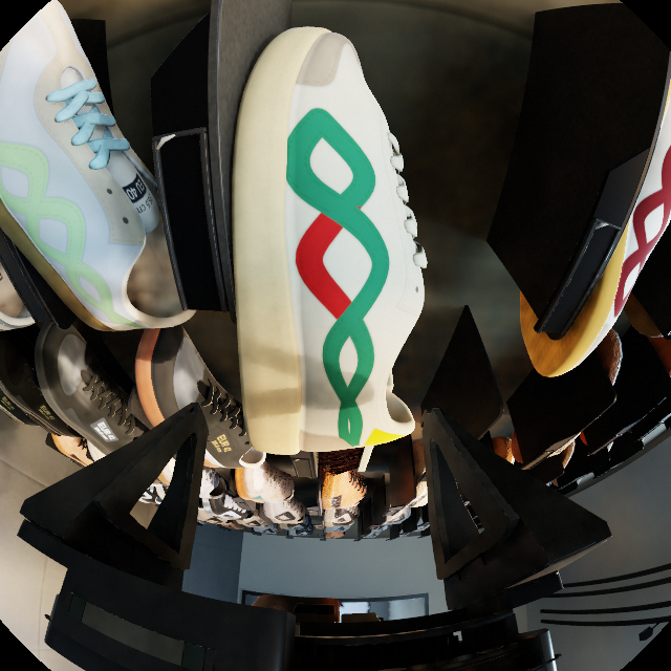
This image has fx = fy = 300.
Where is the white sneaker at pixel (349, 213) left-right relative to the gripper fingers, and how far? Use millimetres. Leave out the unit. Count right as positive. 15
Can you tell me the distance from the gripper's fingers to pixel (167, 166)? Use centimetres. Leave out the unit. 11.1
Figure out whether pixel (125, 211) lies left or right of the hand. left
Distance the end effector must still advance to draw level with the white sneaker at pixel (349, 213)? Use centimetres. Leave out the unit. 3.6
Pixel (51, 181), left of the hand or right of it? left
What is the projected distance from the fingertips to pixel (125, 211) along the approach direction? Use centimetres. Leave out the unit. 5.4
